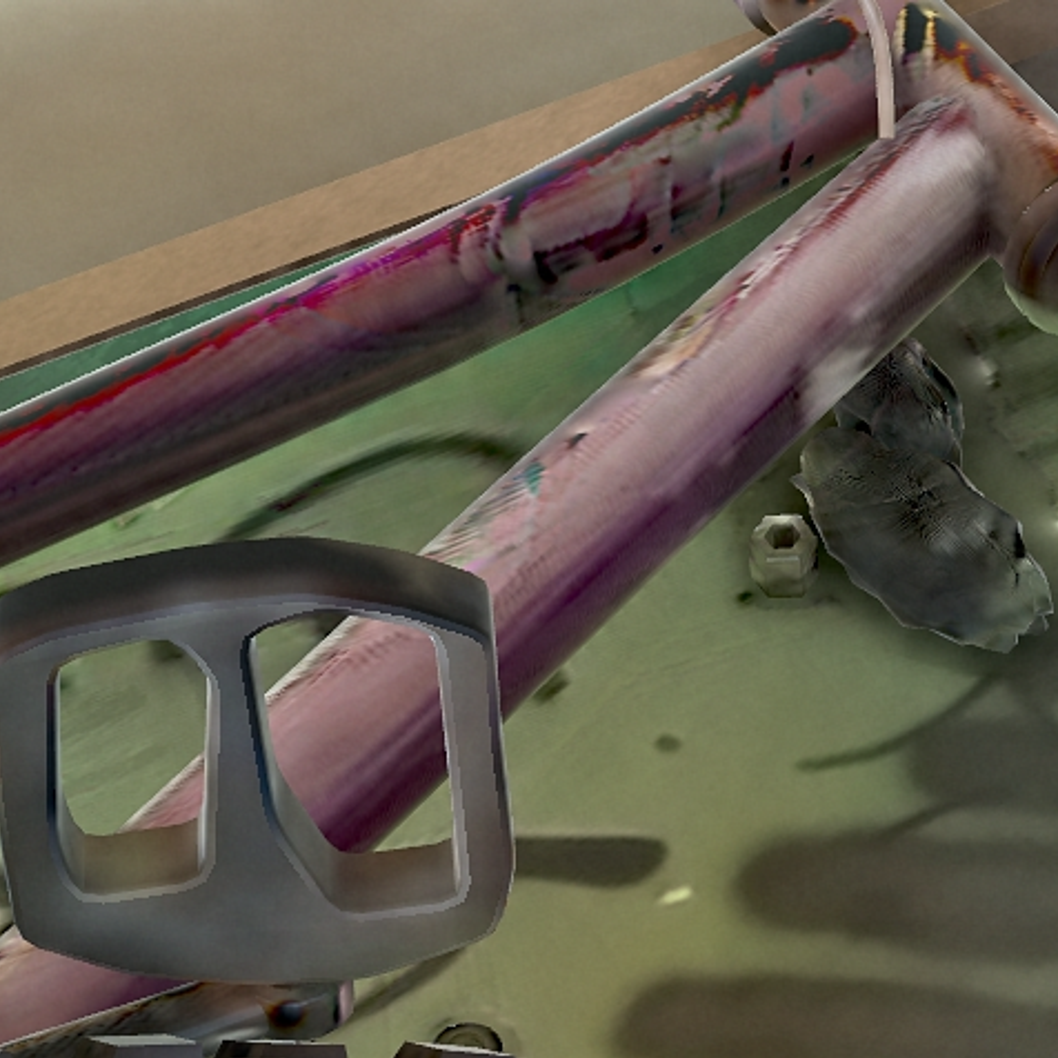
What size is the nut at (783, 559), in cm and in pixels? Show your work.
Real span: about 2.1 cm
Edges: (783, 515), (783, 597)
Span in the image = 597 - 515 = 82 px
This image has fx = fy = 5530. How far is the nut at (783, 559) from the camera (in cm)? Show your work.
Distance = focal length * real span / span in the image = 5530 * 2.1 / 82 = 141.6 cm
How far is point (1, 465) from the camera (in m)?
1.329
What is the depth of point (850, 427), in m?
1.447
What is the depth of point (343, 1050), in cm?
56.6
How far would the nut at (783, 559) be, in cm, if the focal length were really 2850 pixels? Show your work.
Distance = focal length * real span / span in the image = 2850 * 2.1 / 82 = 73.0 cm
